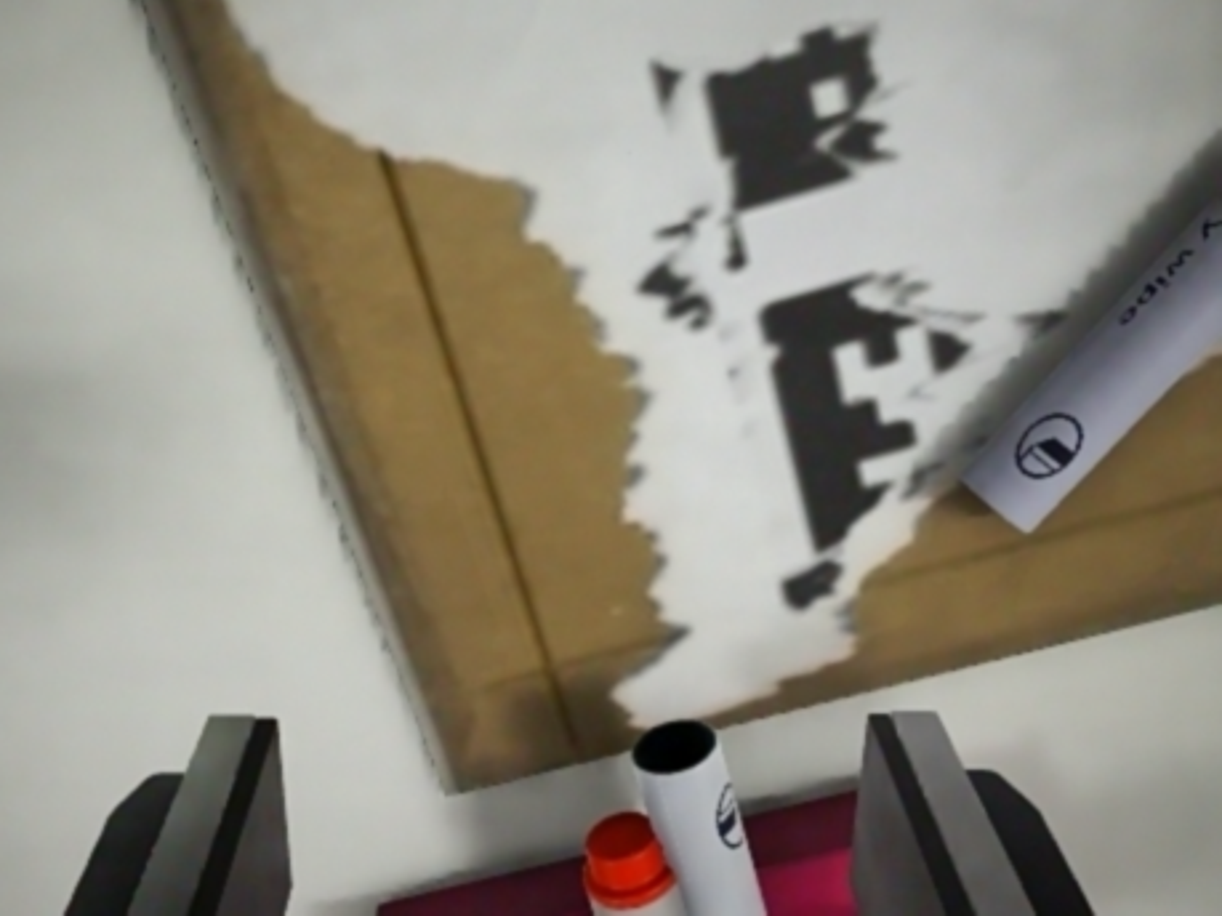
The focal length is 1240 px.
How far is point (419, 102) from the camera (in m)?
0.222
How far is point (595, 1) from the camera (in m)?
0.217
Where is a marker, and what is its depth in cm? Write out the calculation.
Location: (725, 877)
Endpoints: (655, 835), (737, 812)
Size in the image = √((737 − 655)² + (835 − 812)²) = 85 px
Physical size ≈ 1.6 cm
Depth = focal length × physical size ÷ size in the image = 1240 × 1.6 ÷ 85 = 23.3 cm
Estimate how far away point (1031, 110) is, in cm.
22.5
